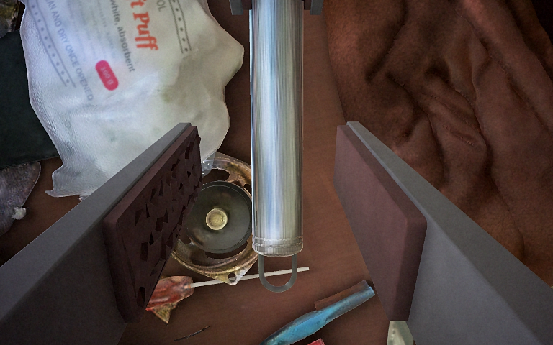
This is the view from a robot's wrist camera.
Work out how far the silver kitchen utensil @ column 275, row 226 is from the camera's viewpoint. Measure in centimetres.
The depth is 10.3 cm.
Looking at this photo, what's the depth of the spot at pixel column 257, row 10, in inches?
Depth: 4.1 in.
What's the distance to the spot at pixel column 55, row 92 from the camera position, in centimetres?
About 20.1 cm from the camera.
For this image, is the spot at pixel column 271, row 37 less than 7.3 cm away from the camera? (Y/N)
N
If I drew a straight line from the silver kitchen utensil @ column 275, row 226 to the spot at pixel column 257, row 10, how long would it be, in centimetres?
That's roughly 6.9 cm.
